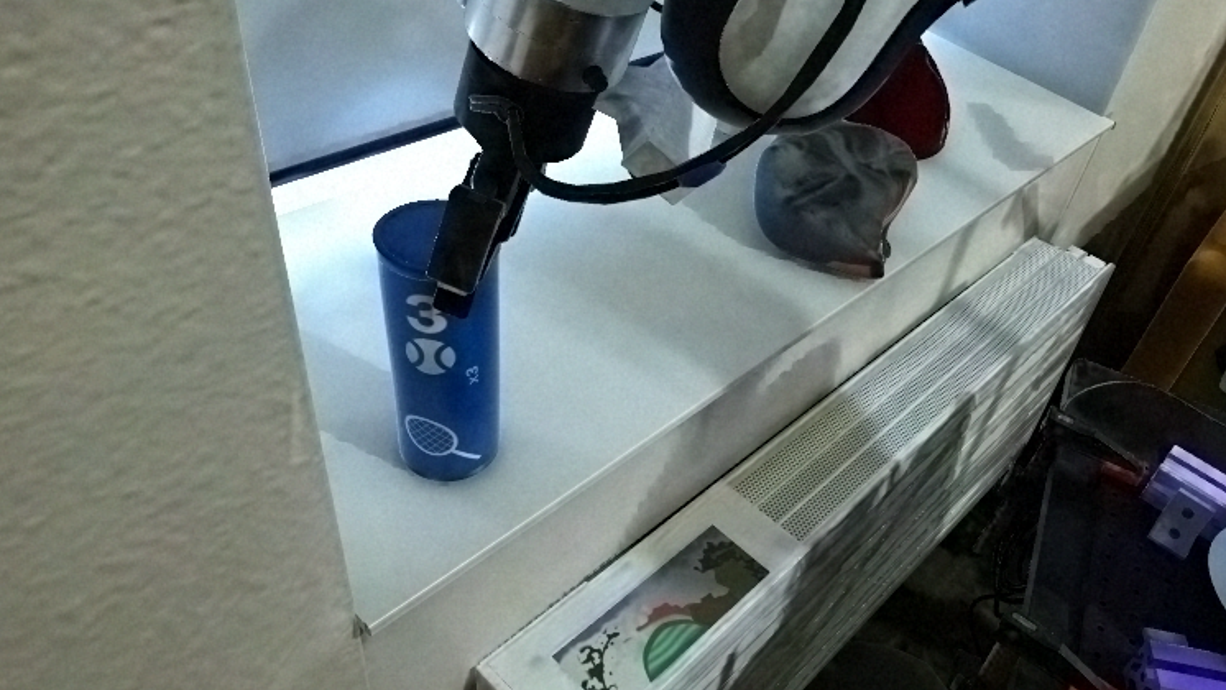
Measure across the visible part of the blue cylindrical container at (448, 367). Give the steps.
True size ≈ 7.2 cm
Opposite edges: (391, 370), (499, 366)
Apparent size = √((499 − 391)² + (370 − 366)²) = 108 px
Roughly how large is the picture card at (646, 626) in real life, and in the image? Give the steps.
True size ≈ 19.9 cm
Opposite edges: (581, 687), (736, 545)
Apparent size = √((736 − 581)² + (687 − 545)²) = 210 px
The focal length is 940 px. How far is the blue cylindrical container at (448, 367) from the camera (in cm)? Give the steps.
Distance = focal length × true size / apparent size = 940 × 7.2 / 108 = 62.7 cm
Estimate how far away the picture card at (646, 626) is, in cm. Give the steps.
Distance = focal length × true size / apparent size = 940 × 19.9 / 210 = 89.1 cm
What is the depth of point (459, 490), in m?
0.703
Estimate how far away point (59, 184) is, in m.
0.336
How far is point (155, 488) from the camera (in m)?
0.439
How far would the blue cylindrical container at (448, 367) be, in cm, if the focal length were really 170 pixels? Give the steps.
Distance = focal length × true size / apparent size = 170 × 7.2 / 108 = 11.3 cm
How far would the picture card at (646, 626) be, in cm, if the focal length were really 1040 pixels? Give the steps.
Distance = focal length × true size / apparent size = 1040 × 19.9 / 210 = 98.6 cm
